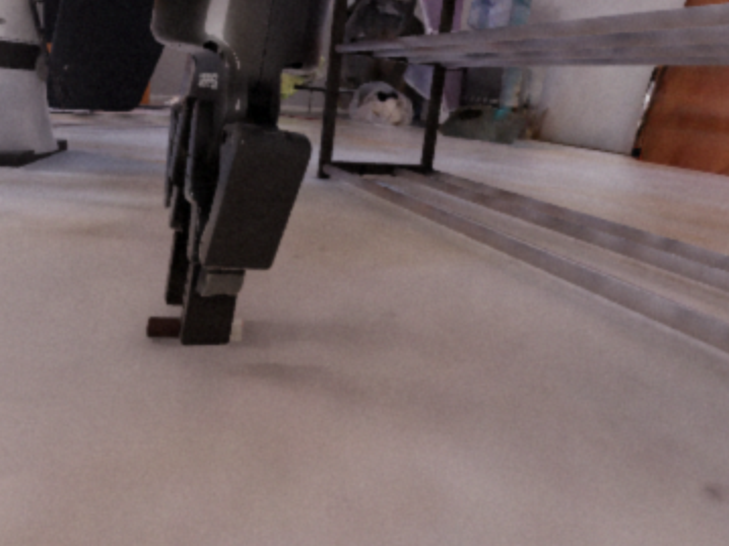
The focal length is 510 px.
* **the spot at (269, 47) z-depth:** 18.2 cm
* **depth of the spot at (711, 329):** 28.8 cm
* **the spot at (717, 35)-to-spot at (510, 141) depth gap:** 143.7 cm
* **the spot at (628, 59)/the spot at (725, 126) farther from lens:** The spot at (725, 126)
